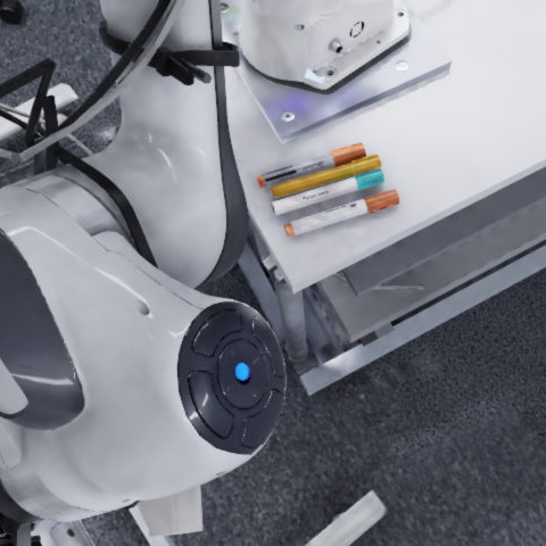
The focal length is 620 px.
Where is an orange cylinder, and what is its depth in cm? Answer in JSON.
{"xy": [330, 175], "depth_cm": 74.5}
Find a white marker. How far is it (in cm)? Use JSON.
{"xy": [319, 193], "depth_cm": 73.3}
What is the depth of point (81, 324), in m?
0.266
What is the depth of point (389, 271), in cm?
92.0
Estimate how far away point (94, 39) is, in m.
1.786
